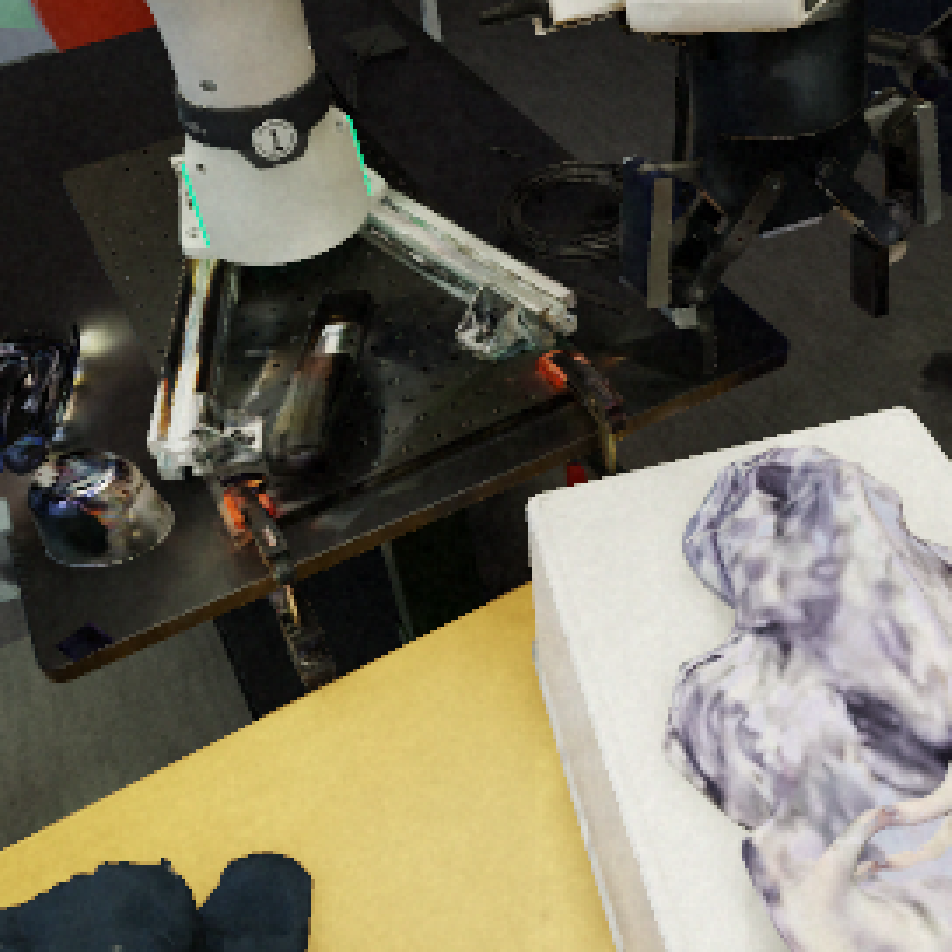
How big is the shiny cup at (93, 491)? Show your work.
True size ≈ 8.5 cm
Opposite edges: (77, 451), (121, 563)
Size in pixels = √((121 - 77)² + (563 - 451)²) = 120 px
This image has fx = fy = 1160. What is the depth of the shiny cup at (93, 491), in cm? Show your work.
Distance = focal length × true size / size in pixels = 1160 × 8.5 / 120 = 82.2 cm
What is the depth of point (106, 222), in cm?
115.0
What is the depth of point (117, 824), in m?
0.77
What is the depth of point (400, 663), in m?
0.85
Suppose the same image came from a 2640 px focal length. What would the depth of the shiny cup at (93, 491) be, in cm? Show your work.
Distance = focal length × true size / size in pixels = 2640 × 8.5 / 120 = 187.0 cm
